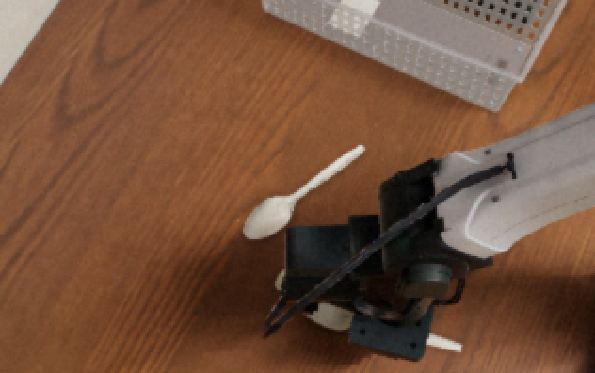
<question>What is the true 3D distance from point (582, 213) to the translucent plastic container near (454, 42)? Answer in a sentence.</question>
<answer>The distance separating point (582, 213) and the translucent plastic container near (454, 42) is roughly 251 mm.</answer>
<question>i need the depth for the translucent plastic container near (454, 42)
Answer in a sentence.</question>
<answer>In this image, the depth of the translucent plastic container near (454, 42) is roughly 996 mm.</answer>
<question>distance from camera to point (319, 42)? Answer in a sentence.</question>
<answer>From the viewpoint of this photo, point (319, 42) is 1004 mm away.</answer>
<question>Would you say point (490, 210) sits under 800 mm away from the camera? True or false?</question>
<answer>true</answer>
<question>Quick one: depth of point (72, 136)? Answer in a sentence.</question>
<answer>The range from the camera to point (72, 136) is 949 mm.</answer>
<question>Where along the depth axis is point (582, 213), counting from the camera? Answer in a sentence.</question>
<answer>Point (582, 213) has a depth from the camera of 904 mm.</answer>
